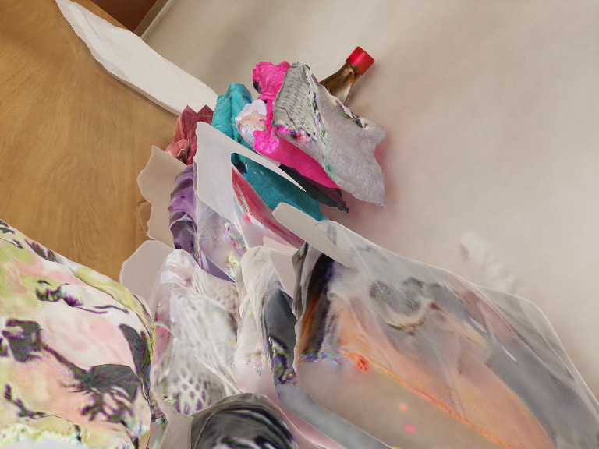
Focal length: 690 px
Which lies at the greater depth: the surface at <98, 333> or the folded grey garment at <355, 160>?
folded grey garment at <355, 160>
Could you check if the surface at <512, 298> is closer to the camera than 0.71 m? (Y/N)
Y
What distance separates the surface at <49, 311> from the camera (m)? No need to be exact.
0.28
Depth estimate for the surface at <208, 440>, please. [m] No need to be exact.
0.27
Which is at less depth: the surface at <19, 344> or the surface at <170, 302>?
surface at <19, 344>
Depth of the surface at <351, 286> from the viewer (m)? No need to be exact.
0.28
